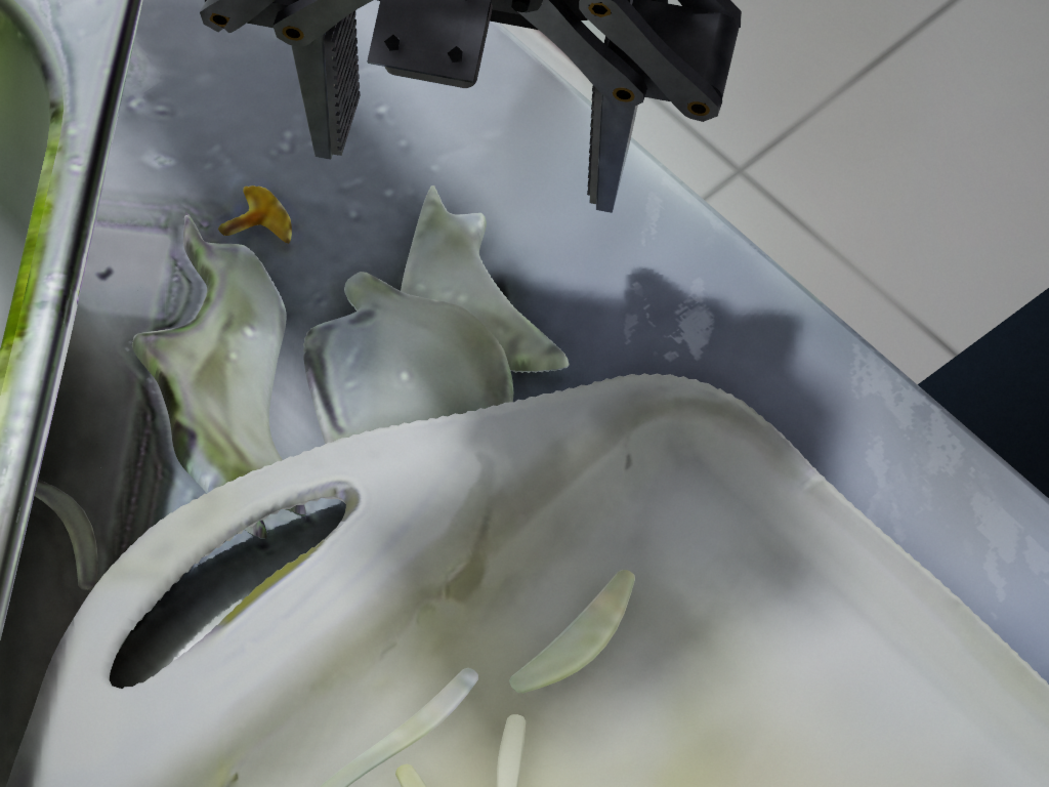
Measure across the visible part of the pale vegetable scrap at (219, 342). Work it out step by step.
Actual span ≈ 4.3 cm
Edges: (148, 371), (286, 315)
Span in the image = √((286 − 148)² + (371 − 315)²) = 149 px
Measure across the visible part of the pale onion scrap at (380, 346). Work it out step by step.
Actual span ≈ 6.5 cm
Edges: (309, 389), (493, 281)
Span in the image = √((493 − 309)² + (389 − 281)²) = 213 px
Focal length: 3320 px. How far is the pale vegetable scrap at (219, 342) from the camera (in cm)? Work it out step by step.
Distance = focal length × actual span / span in the image = 3320 × 4.3 / 149 = 95.8 cm
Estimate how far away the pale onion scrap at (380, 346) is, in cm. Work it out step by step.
Distance = focal length × actual span / span in the image = 3320 × 6.5 / 213 = 101.3 cm
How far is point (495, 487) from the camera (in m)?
0.903
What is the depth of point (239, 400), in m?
0.932
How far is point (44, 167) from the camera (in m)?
0.867
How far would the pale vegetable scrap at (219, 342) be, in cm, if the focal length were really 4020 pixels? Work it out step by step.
Distance = focal length × actual span / span in the image = 4020 × 4.3 / 149 = 116.0 cm
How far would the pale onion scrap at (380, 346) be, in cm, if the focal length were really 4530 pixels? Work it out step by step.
Distance = focal length × actual span / span in the image = 4530 × 6.5 / 213 = 138.2 cm
